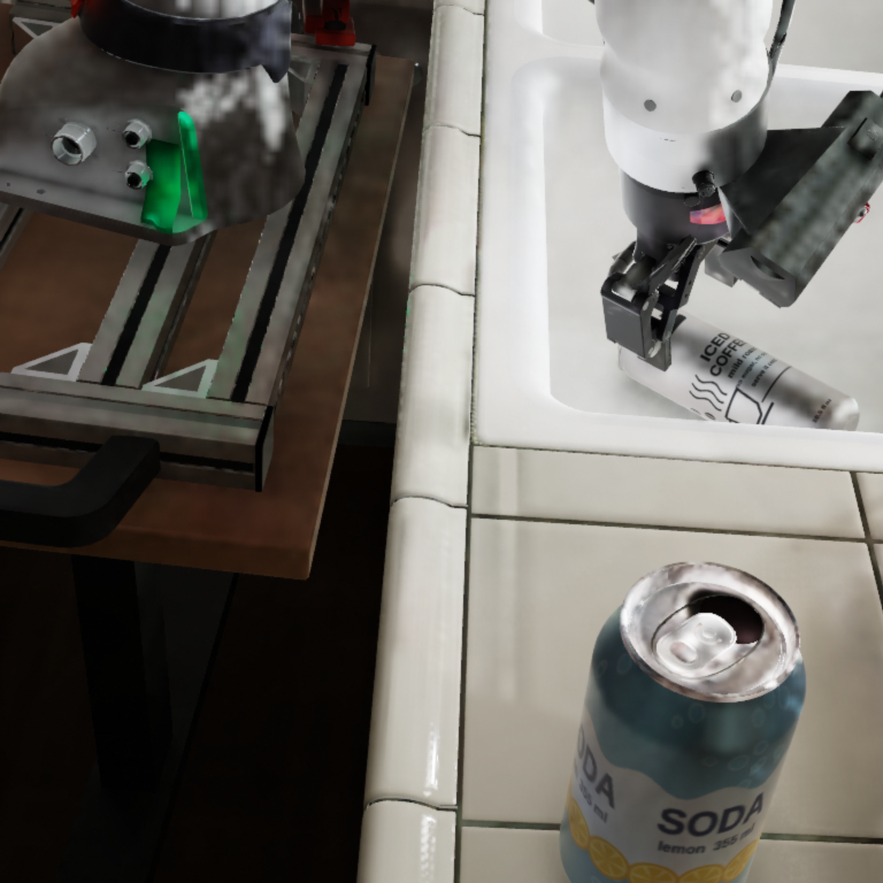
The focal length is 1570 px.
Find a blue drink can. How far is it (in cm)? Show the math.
Pixel: (686, 769)
Edges: (581, 711), (788, 749)
Size in pixels = √((788 - 581)² + (749 - 711)²) = 210 px
Real size ≈ 6.4 cm
Depth = focal length × real size / size in pixels = 1570 × 6.4 / 210 = 47.8 cm
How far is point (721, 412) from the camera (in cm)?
101.1
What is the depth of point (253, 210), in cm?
104.3
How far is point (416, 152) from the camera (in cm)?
167.0
